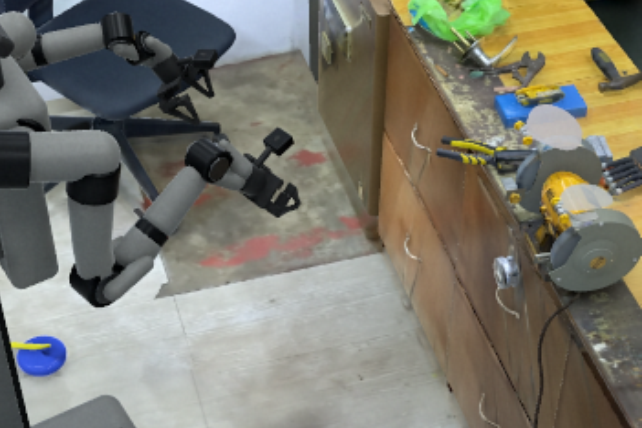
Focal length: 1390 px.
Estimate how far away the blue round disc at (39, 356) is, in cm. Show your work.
Physical size ≈ 12.5 cm
Edge pixels: (18, 362), (65, 350)
Apparent size = sqrt((65 - 18)^2 + (362 - 350)^2) = 49 px
Distance = focal length * physical size / apparent size = 1390 * 12.5 / 49 = 354.6 cm
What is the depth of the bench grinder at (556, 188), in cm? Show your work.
Physical size ≈ 33.4 cm
Edge pixels: (523, 122), (605, 286)
Apparent size = sqrt((605 - 523)^2 + (286 - 122)^2) = 183 px
Distance = focal length * physical size / apparent size = 1390 * 33.4 / 183 = 253.7 cm
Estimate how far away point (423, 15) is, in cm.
313.8
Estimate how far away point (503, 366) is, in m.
2.95
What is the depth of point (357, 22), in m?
3.54
